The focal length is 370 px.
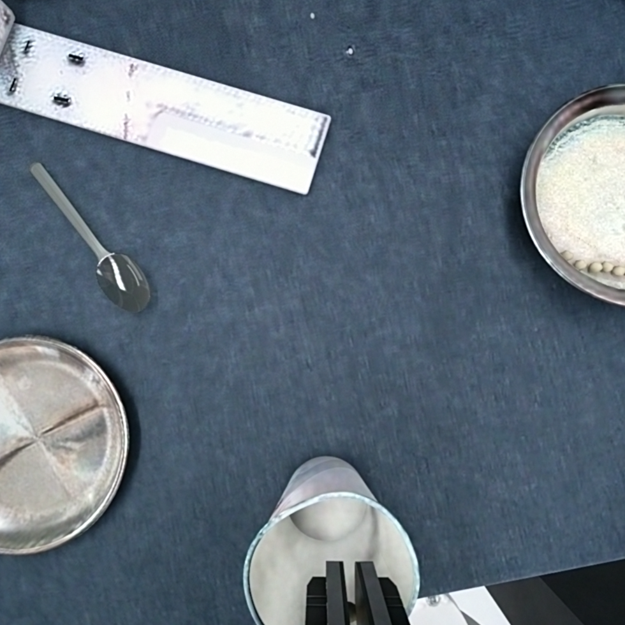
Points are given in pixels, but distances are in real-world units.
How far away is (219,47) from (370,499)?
0.309 m

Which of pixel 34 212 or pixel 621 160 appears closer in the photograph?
pixel 621 160

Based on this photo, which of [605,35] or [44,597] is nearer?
[44,597]

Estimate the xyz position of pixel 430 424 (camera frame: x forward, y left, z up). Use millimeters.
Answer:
(249, -80, -76)

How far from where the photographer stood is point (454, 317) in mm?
254

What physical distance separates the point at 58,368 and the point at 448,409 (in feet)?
0.878

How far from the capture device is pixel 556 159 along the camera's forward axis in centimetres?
23.4

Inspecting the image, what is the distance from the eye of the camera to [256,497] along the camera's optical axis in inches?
9.75

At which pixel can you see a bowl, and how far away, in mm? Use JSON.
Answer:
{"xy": [609, 101], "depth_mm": 225}

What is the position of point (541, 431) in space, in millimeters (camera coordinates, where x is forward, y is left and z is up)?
(248, -154, -80)

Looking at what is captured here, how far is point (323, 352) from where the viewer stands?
0.254 meters

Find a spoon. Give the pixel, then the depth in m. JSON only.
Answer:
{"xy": [134, 291], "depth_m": 0.256}

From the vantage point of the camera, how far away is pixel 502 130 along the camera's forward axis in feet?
0.861

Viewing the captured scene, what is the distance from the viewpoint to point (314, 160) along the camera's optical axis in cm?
25.8

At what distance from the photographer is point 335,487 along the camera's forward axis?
0.591 feet

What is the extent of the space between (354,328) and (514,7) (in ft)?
0.853

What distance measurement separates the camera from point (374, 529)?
0.717ft

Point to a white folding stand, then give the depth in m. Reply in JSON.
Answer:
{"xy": [187, 133], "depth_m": 0.260}

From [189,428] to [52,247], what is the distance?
0.524ft
